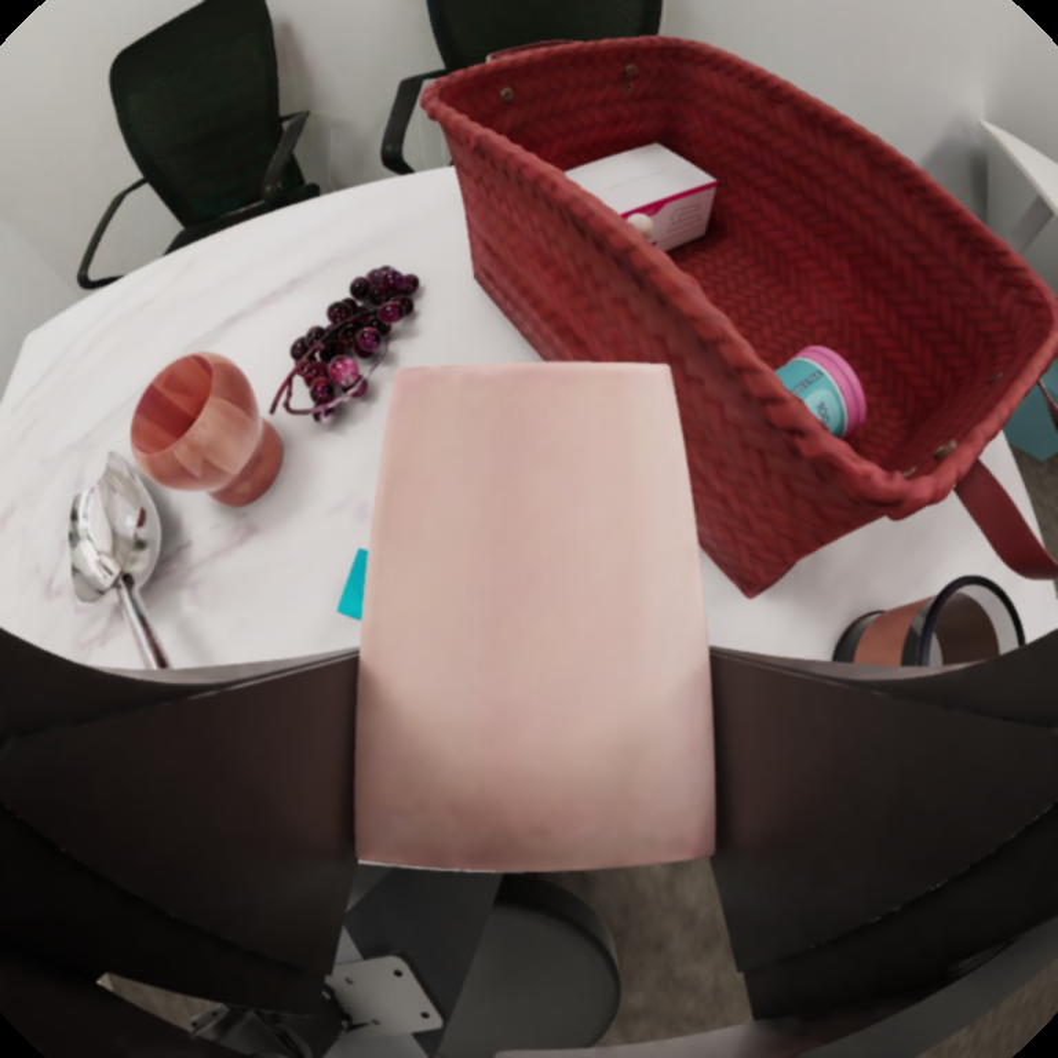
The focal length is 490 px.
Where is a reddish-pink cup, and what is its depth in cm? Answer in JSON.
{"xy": [201, 452], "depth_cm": 25.0}
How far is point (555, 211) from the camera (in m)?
0.20
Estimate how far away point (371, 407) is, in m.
0.35
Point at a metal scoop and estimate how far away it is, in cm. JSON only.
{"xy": [115, 572], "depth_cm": 31.5}
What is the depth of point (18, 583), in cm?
33.4
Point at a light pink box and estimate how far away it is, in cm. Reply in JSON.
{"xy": [547, 725], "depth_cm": 7.5}
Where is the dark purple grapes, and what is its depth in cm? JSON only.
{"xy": [334, 340], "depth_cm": 35.1}
